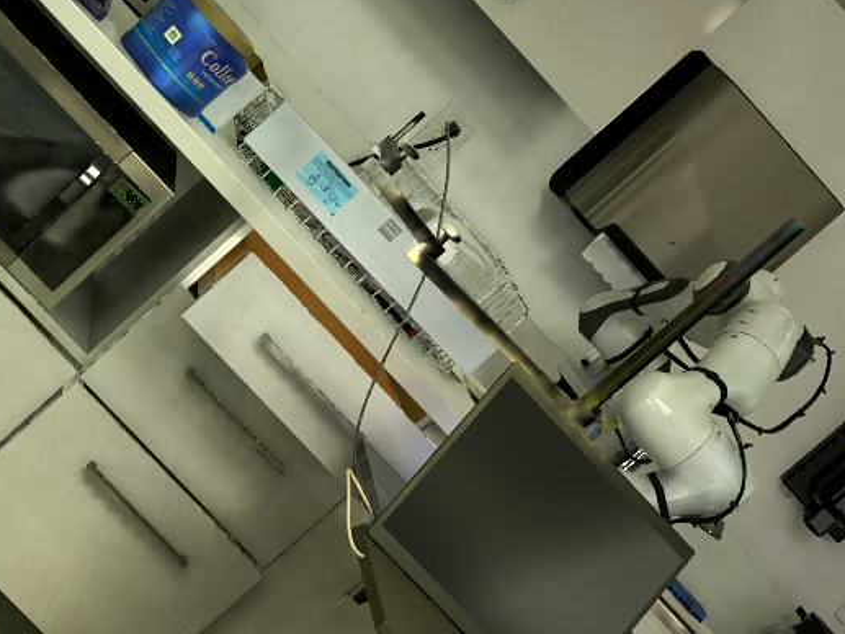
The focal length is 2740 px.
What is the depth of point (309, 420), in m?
4.32
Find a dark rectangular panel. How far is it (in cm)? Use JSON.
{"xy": [564, 512], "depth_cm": 366.1}
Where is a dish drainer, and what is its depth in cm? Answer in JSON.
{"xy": [298, 154], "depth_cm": 458.8}
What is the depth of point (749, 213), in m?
4.88
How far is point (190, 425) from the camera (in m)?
4.53
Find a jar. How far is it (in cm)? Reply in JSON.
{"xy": [180, 71], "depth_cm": 437.0}
